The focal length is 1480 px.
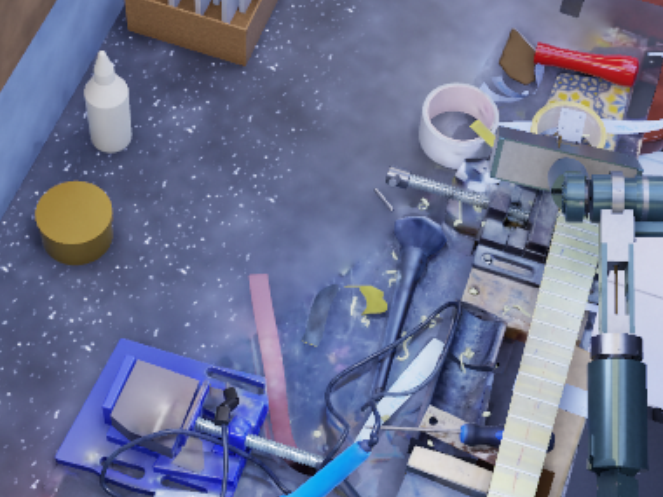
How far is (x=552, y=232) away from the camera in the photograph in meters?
1.624

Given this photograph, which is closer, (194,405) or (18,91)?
(194,405)

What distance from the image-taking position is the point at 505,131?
1.541 metres

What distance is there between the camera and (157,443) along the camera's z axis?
4.933 ft

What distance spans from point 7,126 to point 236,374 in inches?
16.43

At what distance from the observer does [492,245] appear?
1642 mm

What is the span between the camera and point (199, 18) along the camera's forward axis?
1.782 metres

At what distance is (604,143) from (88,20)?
26.45 inches

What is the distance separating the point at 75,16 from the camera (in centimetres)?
183.6

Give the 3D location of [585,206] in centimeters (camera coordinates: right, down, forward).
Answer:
(23.5, -3.9, 136.2)

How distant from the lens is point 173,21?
1.805 m

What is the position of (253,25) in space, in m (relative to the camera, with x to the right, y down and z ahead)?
(-0.095, -0.273, 1.801)

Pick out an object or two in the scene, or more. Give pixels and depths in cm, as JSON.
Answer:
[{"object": "grey block", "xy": [152, 391], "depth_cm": 153.2}, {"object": "glue bottle", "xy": [114, 117], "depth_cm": 169.0}]

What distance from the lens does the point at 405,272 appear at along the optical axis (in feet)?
5.459

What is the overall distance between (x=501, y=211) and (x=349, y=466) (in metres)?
0.402

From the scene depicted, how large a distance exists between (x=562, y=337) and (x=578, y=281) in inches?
2.80
